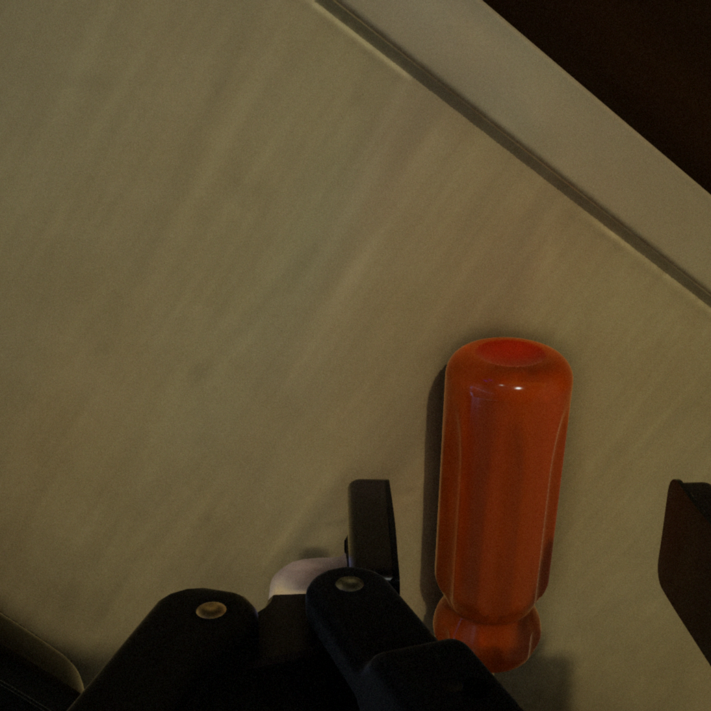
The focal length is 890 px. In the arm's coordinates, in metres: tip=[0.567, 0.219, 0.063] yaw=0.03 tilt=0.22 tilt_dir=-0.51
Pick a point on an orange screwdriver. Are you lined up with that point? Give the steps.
Orange screwdriver: pixel (495, 568)
Where the gripper would land: (459, 424)
Error right in the picture ≈ 0.010 m
Error up in the picture ≈ -0.037 m
Picture right, in the arm's axes = (cos(yaw), sin(yaw)) = (cos(0.03), sin(0.03)) = (1.000, 0.030)
Picture up, in the arm's axes = (-sin(yaw), cos(yaw)) = (-0.030, 1.000)
Move = error right × picture right + error up × picture up = 0.010 × (1.000, 0.030) + (-0.037) × (-0.030, 1.000) = (0.011, -0.037) m
New position = tip + move = (0.567, 0.219) + (0.011, -0.037) = (0.578, 0.182) m
Distance to move = √(0.011² + (-0.037)²) = 0.039 m
Lined up (within 0.02 m)? 0.039 ≥ 0.02, so no
